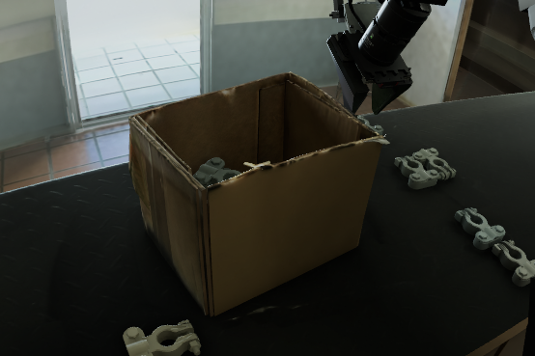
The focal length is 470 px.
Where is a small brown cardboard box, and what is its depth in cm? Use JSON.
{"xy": [244, 231], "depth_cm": 38.6}
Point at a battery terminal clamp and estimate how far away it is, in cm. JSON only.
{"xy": [145, 346], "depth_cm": 36.9}
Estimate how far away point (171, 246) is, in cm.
43.3
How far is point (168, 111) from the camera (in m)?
0.44
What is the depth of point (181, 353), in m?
0.38
